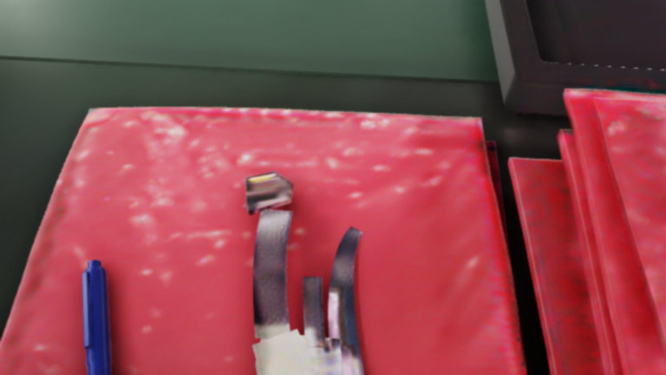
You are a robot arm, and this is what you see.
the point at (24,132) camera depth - 322 mm
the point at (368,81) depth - 352 mm
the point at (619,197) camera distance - 256 mm
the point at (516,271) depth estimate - 278 mm
